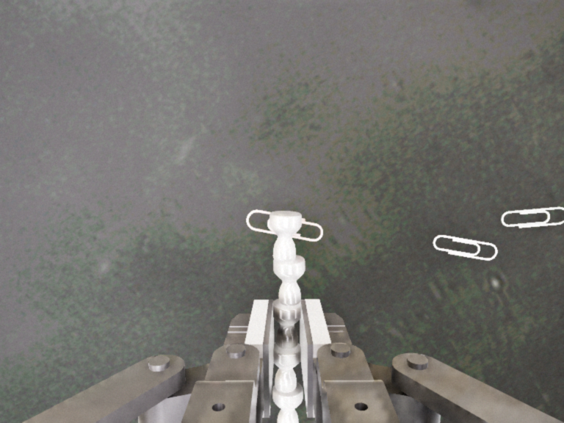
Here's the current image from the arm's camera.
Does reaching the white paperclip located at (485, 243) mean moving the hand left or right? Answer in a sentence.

To grasp the white paperclip located at (485, 243), the jaws have to slide right.

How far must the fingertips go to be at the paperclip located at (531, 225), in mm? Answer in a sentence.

Distance from the claw tips to the paperclip located at (531, 225) is estimated at 114 millimeters.

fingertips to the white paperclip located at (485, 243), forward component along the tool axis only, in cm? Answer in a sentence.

The along-axis distance from the fingertips to the white paperclip located at (485, 243) works out to 3.9 centimeters.

